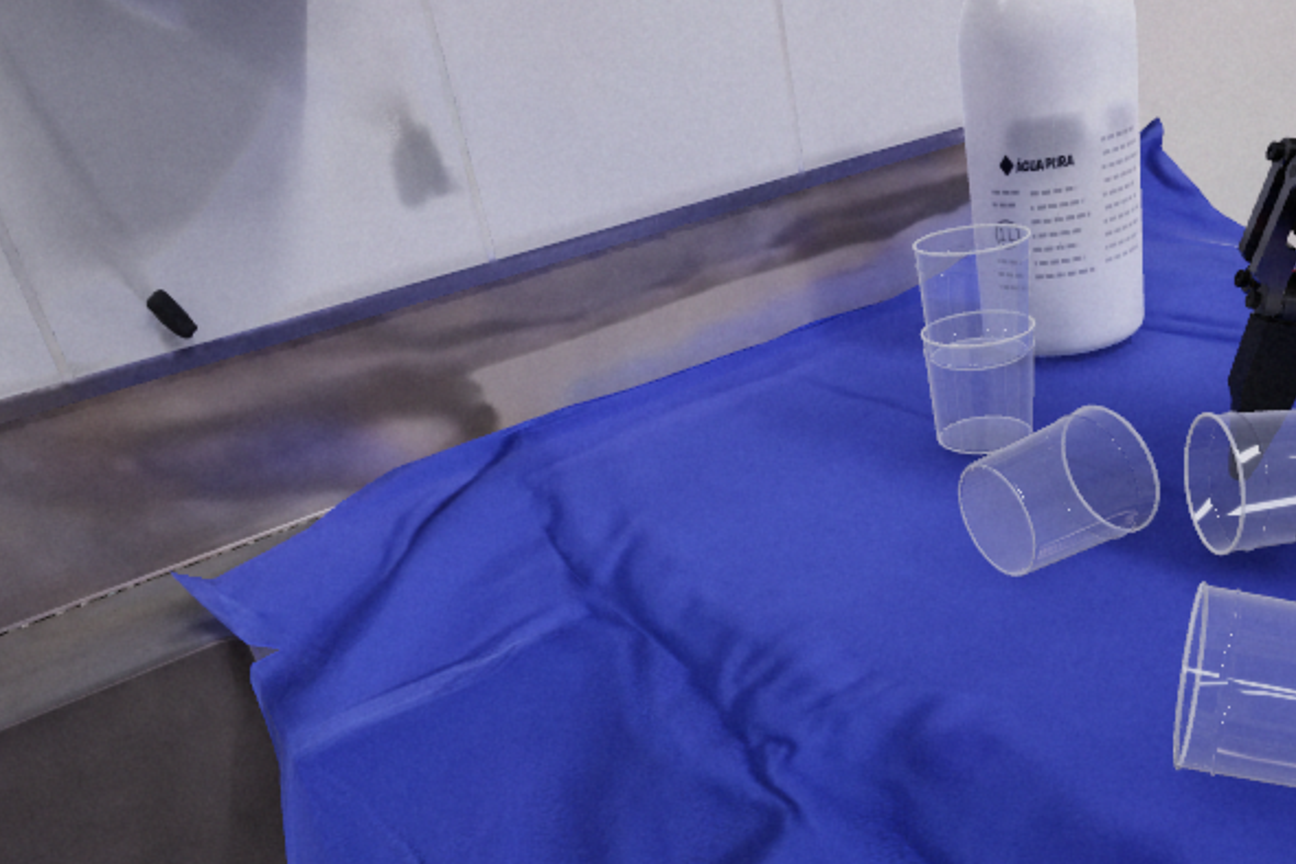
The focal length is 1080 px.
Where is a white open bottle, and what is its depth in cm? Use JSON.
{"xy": [1064, 110], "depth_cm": 51.6}
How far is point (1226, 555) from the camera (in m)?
0.380
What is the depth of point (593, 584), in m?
0.438
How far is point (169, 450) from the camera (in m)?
0.513
